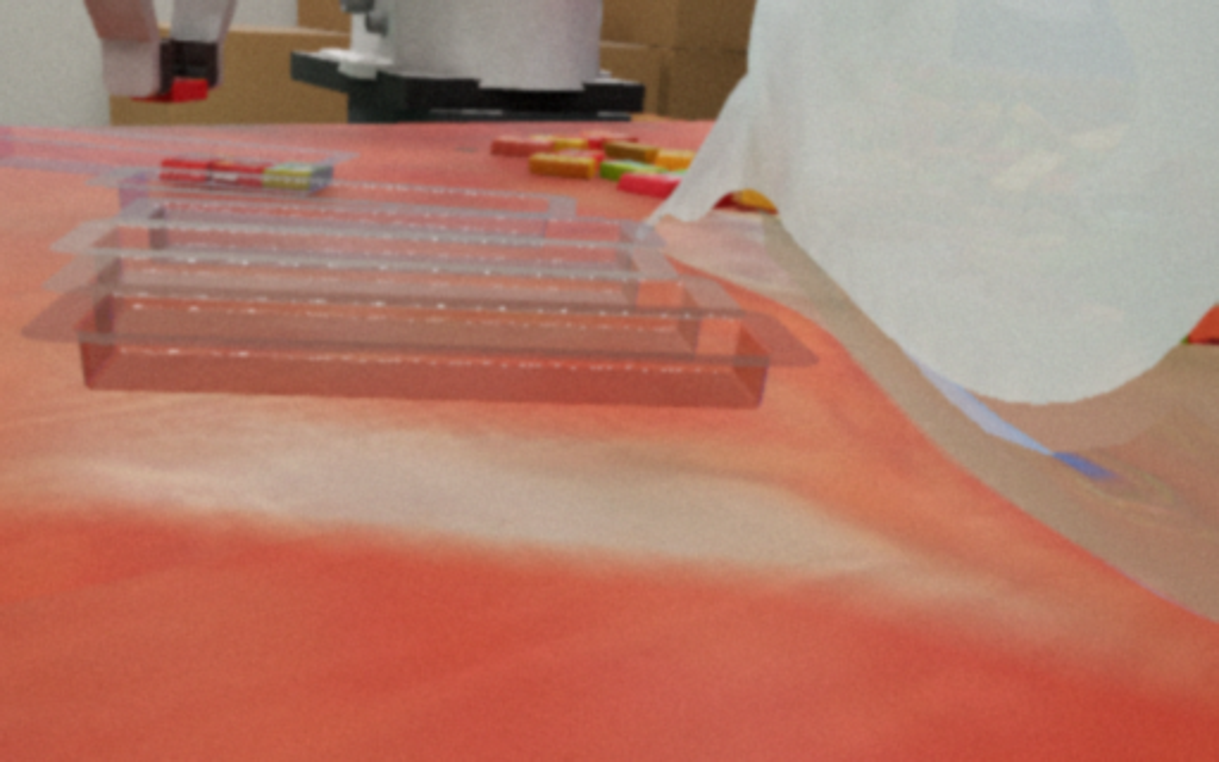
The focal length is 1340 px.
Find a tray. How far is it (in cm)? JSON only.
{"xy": [279, 239], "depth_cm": 32.3}
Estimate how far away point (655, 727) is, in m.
0.14
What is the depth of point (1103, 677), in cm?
15.7
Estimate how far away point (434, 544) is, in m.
0.18
